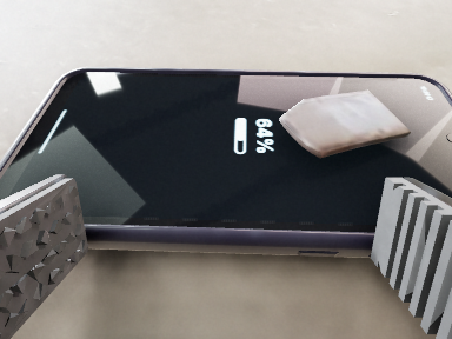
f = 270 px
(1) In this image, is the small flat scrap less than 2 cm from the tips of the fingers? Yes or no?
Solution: no
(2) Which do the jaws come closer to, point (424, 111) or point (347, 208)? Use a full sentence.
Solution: Out of point (424, 111) and point (347, 208), the TCP is closer to point (347, 208).
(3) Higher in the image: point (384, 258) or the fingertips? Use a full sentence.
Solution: The fingertips are higher in the image.
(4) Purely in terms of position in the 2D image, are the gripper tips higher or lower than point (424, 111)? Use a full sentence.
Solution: The gripper tips are lower in the 2D image.
